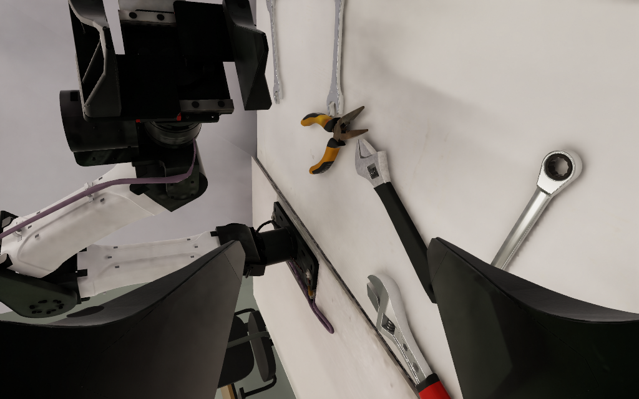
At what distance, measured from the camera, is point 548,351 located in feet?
0.236

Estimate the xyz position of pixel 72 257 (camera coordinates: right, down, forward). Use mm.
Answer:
(-346, 81, 500)

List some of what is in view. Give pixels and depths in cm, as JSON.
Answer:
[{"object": "silver open end wrench", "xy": [334, 98], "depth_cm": 44.2}, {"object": "small silver ratchet ring wrench", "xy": [544, 189], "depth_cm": 22.4}, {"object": "yellow long nose pliers", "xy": [334, 147], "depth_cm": 45.2}, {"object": "adjustable wrench", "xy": [382, 300], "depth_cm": 40.4}]

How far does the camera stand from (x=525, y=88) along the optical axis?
0.232 m

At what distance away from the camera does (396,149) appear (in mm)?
362

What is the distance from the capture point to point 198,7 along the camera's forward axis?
0.974 ft

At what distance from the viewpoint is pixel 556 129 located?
0.717 ft

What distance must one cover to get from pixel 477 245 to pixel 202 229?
0.753m

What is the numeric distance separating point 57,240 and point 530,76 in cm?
48.4

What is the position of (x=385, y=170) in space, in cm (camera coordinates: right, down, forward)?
(7.0, -3.1, 37.7)

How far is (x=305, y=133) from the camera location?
0.561 metres

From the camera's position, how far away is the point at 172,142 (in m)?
0.368

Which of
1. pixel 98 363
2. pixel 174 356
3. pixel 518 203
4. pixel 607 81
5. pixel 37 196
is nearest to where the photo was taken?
pixel 98 363

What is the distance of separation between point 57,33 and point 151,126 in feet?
1.363

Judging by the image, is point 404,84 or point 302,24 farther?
point 302,24

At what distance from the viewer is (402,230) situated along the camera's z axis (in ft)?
1.180

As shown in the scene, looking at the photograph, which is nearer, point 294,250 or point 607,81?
point 607,81

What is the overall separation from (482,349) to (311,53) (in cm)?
46.7
